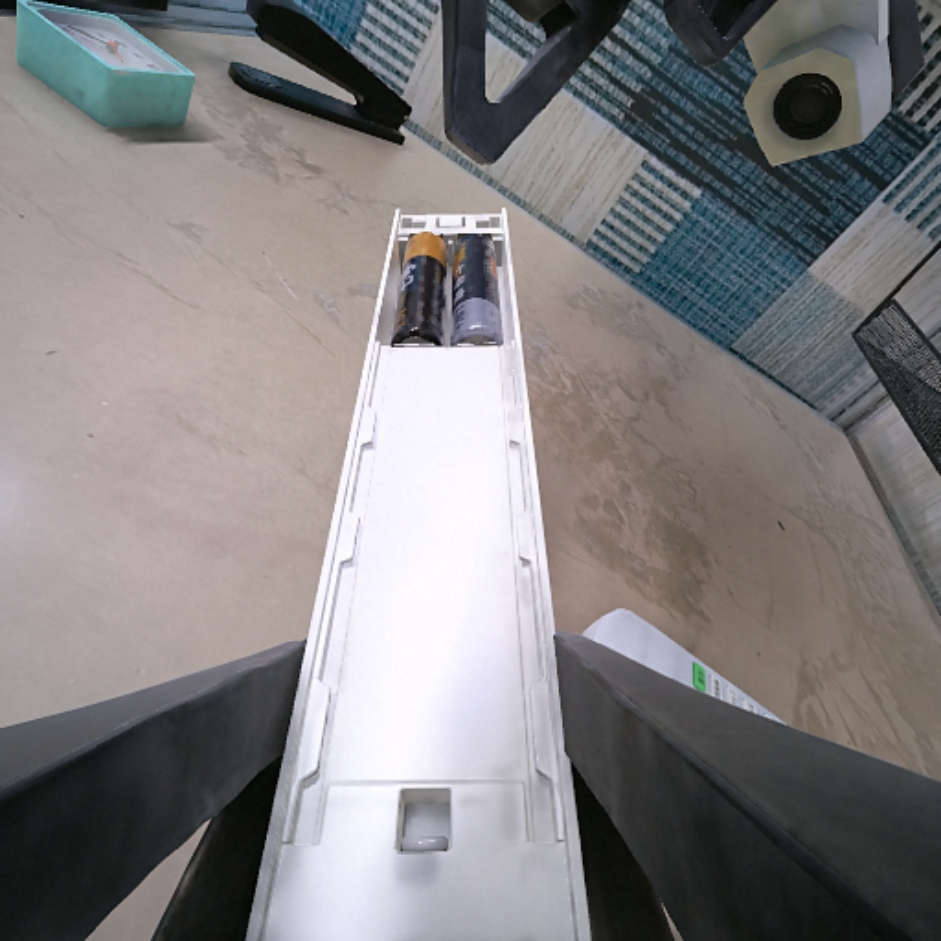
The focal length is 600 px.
Quick one: lateral offset from the jaws to the mint green alarm clock @ (70, 59)? Tell me briefly. -> It's 19.2 cm to the left.
From the camera, how far is the mint green alarm clock @ (70, 59)? Tell me briefly. -> 29.4 cm.
